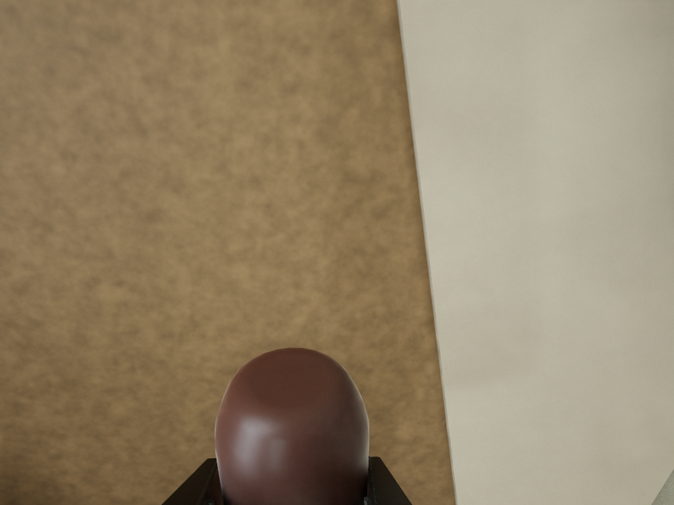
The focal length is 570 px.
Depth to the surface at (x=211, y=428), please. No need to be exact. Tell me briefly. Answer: 0.12m from the camera.
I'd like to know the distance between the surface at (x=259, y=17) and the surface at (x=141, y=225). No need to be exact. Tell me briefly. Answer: About 0.04m.
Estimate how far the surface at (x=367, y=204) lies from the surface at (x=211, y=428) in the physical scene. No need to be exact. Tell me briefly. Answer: Just about 0.06m.
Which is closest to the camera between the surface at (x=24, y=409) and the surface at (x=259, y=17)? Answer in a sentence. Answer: The surface at (x=259, y=17) is nearer.
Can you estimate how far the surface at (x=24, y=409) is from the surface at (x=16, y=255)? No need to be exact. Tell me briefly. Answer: ~0.03m
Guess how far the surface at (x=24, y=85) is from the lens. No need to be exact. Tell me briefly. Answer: Close to 0.08m.
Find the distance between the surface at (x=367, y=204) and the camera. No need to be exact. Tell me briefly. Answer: Somewhere near 0.10m.
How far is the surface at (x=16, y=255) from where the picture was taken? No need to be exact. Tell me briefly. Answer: Somewhere near 0.10m.
